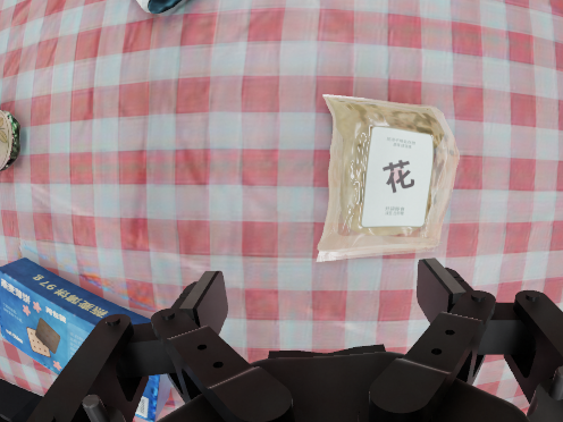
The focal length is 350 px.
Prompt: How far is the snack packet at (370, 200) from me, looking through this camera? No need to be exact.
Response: That's 23 centimetres.

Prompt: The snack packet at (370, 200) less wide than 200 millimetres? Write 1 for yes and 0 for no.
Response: 1

